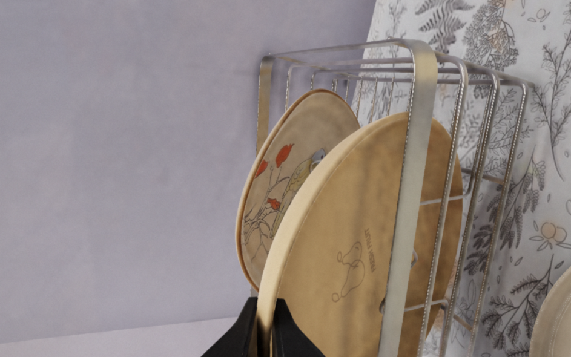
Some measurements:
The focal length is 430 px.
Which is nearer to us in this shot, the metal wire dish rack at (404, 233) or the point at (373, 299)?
metal wire dish rack at (404, 233)
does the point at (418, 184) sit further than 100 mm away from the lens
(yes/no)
yes
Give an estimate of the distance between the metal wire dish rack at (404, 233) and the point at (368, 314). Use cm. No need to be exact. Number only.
8
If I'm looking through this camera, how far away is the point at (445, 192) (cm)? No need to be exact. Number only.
25
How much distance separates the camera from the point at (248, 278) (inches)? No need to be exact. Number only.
13
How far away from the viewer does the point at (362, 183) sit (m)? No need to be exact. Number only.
0.26
